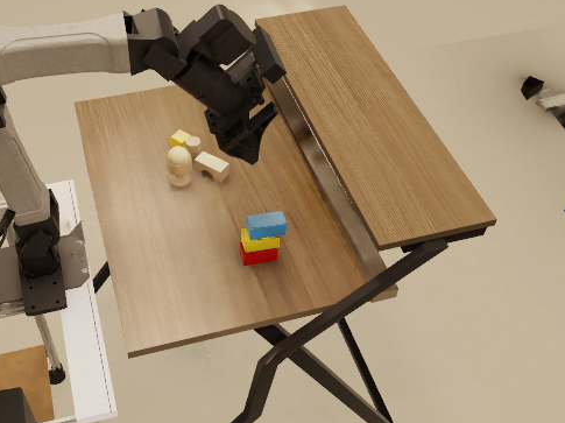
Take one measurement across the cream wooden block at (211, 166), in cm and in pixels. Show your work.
Actual span ≈ 7.0 cm
Edge pixels: (195, 158), (228, 175)
Apparent span = √((228 - 195)² + (175 - 158)²) = 37 px
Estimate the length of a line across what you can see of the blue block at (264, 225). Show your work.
Actual span ≈ 6.7 cm
Edge pixels: (245, 228), (286, 222)
Apparent span = √((286 - 245)² + (228 - 222)²) = 41 px
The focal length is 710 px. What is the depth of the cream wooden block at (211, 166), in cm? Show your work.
Distance from the camera = focal length · actual span / apparent span = 710 · 7.0 / 37 = 134.3 cm
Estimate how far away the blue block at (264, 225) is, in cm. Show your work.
Distance from the camera = focal length · actual span / apparent span = 710 · 6.7 / 41 = 116.0 cm
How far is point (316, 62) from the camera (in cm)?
137.7
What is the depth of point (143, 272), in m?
1.21
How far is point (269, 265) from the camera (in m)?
1.22
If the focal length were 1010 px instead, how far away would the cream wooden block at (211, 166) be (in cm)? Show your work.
Distance from the camera = focal length · actual span / apparent span = 1010 · 7.0 / 37 = 191.1 cm
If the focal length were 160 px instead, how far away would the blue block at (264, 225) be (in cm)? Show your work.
Distance from the camera = focal length · actual span / apparent span = 160 · 6.7 / 41 = 26.1 cm
